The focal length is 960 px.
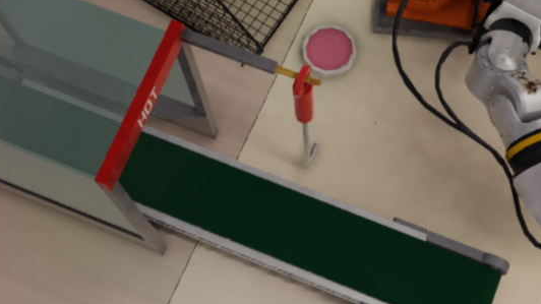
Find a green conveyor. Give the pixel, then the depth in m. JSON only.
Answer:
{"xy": [318, 242], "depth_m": 1.061}

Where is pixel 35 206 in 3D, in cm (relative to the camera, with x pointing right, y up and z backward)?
(-28.7, -6.7, -117.0)

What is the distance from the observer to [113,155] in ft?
2.801

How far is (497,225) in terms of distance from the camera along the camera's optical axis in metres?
1.132

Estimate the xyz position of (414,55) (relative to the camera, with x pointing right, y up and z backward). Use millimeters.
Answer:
(182, 122, -1203)

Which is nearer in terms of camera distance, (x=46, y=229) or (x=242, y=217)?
(x=242, y=217)

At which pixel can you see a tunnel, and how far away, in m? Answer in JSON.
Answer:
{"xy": [46, 92], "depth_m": 0.901}

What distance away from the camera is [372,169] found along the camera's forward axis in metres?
1.161

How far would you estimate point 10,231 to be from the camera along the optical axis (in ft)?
3.815

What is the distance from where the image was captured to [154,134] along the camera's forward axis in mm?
1111

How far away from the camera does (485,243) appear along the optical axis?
1.126 metres

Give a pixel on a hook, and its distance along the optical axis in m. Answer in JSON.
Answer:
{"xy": [300, 89], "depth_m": 0.876}

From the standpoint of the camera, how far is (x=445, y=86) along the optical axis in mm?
1188

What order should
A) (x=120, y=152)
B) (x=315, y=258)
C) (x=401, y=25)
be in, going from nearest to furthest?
1. (x=120, y=152)
2. (x=315, y=258)
3. (x=401, y=25)

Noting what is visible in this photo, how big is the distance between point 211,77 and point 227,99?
0.036m

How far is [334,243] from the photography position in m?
1.059

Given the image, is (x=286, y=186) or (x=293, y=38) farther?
(x=293, y=38)

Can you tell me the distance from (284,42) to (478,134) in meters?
0.270

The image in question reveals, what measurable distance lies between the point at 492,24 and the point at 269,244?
346mm

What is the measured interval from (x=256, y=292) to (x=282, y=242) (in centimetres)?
9.3
